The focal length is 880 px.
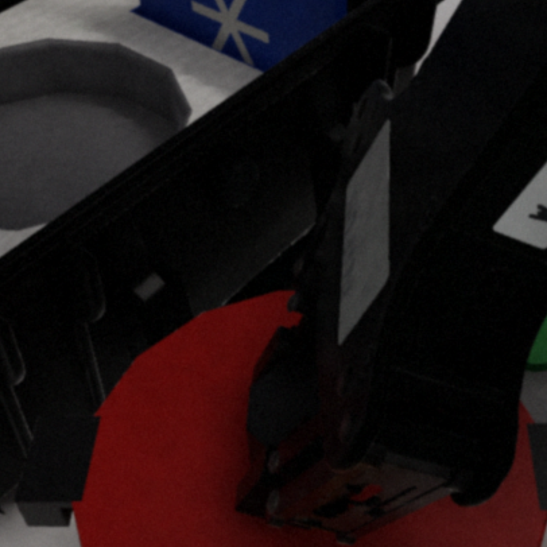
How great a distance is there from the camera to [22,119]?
1.405ft

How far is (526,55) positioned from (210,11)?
313mm

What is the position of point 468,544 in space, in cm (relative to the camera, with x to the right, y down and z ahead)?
(4.5, 6.2, 19.7)

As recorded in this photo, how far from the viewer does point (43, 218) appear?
0.379 meters

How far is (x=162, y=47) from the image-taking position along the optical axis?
41.6 centimetres

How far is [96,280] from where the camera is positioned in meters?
0.249

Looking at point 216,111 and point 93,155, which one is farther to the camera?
point 93,155

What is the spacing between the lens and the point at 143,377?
0.236 meters

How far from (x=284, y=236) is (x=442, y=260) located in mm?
233

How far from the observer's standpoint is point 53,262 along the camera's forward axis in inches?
9.79

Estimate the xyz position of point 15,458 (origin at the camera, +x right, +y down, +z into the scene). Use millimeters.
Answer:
(-84, 60, 291)

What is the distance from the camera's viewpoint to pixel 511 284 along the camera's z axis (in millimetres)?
135

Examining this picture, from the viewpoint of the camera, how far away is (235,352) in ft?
0.788

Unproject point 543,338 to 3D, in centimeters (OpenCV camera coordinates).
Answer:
(10.3, 2.5, 33.0)

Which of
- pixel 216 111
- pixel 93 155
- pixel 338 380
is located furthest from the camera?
pixel 93 155

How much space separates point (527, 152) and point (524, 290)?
30mm

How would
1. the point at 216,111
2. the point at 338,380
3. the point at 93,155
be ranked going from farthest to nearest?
the point at 93,155
the point at 216,111
the point at 338,380

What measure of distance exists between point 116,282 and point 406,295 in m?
0.166

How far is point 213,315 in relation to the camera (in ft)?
0.819

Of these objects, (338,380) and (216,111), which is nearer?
(338,380)

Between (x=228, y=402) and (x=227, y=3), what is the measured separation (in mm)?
226

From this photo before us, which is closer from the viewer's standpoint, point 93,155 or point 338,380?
point 338,380

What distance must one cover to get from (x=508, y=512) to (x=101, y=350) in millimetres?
152
